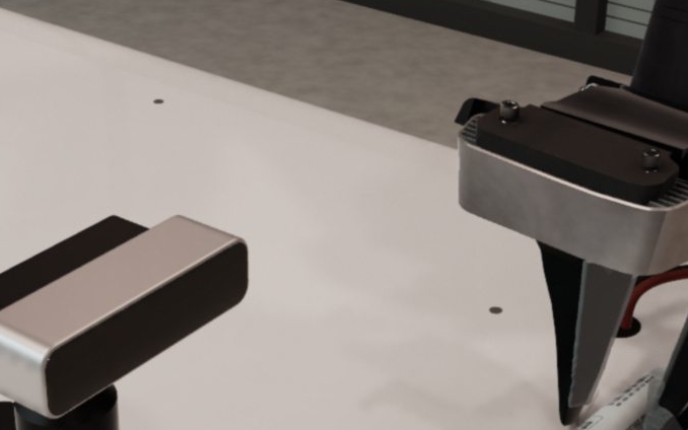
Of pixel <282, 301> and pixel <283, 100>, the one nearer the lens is pixel <282, 301>.
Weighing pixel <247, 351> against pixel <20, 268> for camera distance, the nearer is pixel <20, 268>.
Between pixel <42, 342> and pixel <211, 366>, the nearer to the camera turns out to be pixel <42, 342>.
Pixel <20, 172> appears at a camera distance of 72.2 centimeters.
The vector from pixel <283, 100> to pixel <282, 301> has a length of 20.0 centimeters.
